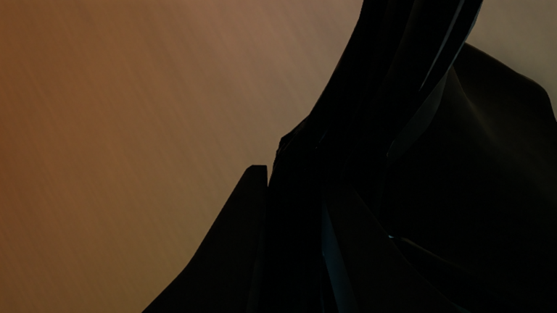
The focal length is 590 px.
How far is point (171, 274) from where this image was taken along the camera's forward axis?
36.8cm

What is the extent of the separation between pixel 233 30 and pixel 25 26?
5.96 inches

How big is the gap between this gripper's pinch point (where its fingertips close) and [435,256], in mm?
30

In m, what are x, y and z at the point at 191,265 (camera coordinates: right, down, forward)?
(-0.010, 0.012, 0.067)

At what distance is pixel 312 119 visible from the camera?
0.292 feet

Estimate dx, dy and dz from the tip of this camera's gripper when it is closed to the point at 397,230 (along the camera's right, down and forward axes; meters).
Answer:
(0.020, 0.008, 0.010)

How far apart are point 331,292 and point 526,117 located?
0.455 ft

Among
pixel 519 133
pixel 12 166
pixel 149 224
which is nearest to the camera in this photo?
pixel 519 133

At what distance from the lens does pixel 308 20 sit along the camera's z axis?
0.296 meters

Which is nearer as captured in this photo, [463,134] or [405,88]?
[405,88]

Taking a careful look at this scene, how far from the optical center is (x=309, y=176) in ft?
0.294

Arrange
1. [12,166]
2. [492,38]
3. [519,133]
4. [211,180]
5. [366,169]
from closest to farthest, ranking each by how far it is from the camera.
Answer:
1. [366,169]
2. [519,133]
3. [492,38]
4. [211,180]
5. [12,166]

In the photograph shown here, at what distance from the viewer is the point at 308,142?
0.089m

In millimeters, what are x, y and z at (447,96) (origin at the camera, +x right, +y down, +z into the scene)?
(42, -15, 146)

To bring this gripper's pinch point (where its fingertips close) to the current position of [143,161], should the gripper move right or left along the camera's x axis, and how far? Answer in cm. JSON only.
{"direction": "left", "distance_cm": 8.4}

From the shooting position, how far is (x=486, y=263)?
0.392 feet

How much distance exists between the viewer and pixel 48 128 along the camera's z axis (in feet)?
1.270

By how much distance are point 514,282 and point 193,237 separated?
255mm

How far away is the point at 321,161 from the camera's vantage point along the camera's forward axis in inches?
3.55

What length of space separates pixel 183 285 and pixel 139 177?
309 mm

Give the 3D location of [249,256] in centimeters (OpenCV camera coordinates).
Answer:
(-0.3, 1.2, 6.9)

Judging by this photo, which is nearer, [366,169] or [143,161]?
[366,169]

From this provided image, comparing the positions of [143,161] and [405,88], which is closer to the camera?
[405,88]

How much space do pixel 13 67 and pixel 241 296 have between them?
377 mm

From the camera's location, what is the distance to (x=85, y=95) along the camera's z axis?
367 mm

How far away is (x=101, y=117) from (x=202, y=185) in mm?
80

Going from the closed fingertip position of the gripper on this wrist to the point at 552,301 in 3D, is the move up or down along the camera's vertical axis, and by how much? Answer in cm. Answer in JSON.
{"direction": "down", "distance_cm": 2.4}
